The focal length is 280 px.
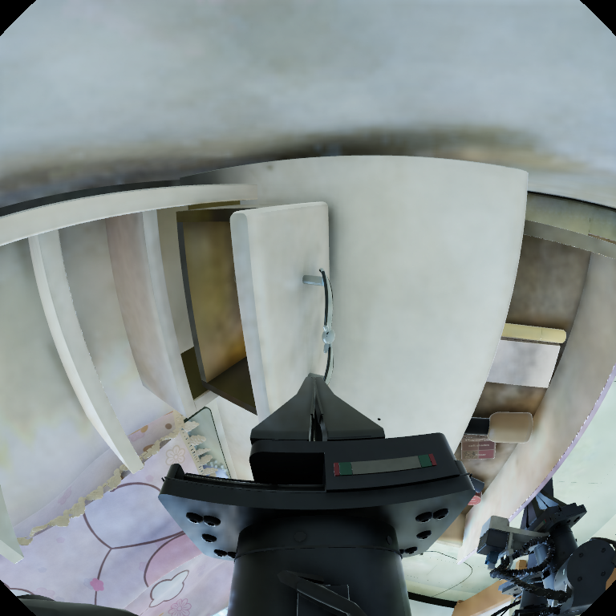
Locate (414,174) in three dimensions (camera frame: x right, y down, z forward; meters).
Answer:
(0.085, -0.106, 0.198)

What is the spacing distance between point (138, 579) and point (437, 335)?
1.866 feet

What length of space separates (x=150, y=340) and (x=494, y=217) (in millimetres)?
334

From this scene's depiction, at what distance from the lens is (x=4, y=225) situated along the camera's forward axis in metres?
0.089

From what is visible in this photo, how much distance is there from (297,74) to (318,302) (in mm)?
177

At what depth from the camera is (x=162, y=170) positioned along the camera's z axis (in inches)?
11.98

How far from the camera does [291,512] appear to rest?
6.5 cm

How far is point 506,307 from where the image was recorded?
0.195 m

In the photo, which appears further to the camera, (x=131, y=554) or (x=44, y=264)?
(x=131, y=554)

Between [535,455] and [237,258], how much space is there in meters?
0.436

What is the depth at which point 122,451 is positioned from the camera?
0.188 meters

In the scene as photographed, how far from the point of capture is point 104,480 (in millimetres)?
208

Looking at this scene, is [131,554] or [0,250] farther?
[131,554]

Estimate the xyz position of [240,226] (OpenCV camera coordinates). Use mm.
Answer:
(-36, -43, 143)

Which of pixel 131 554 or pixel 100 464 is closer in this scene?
pixel 100 464

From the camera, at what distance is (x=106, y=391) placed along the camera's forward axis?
10.95 inches

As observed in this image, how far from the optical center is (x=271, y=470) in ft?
0.286
